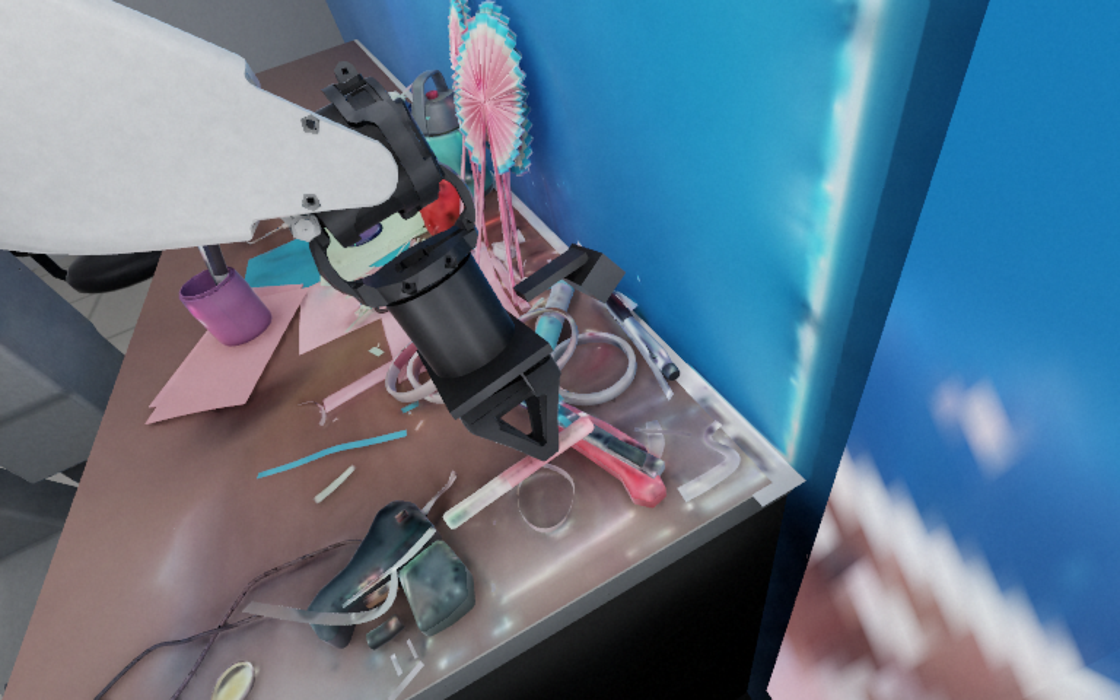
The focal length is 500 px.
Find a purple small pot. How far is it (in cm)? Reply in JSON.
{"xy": [225, 312], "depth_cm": 60.9}
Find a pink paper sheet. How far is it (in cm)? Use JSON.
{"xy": [231, 381], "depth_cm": 59.5}
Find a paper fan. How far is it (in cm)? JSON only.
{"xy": [498, 85], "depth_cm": 48.9}
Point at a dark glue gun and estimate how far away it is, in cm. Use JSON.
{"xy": [436, 582], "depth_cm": 34.6}
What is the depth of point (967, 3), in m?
0.151
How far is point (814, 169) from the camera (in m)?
0.231
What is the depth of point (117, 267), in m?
1.606
